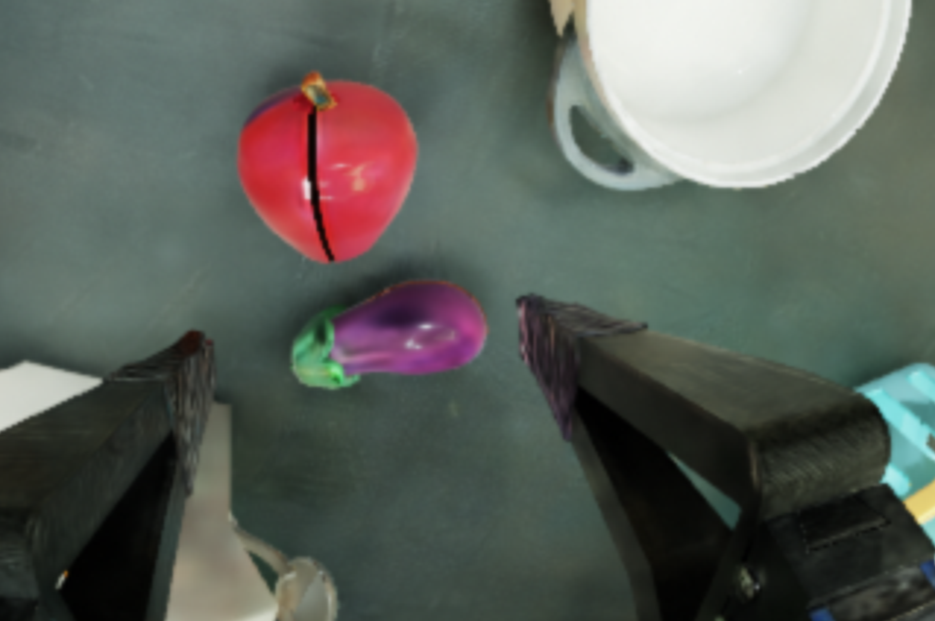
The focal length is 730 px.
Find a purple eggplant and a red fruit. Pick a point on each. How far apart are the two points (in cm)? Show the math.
Purple eggplant: at (335, 338), depth ≈ 25.3 cm
Red fruit: at (370, 177), depth ≈ 19.7 cm
Gap in the image plane ≈ 5.4 cm
Depth gap = 25.3 − 19.7 = 5.6 cm
Distance = √(gap in the image plane² + depth gap²) = √(5.4² + 5.6²) = 7.8 cm
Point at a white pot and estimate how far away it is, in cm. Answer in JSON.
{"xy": [684, 62], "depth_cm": 24.1}
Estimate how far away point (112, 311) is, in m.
0.264
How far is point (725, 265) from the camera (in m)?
0.285
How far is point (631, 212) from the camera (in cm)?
26.9
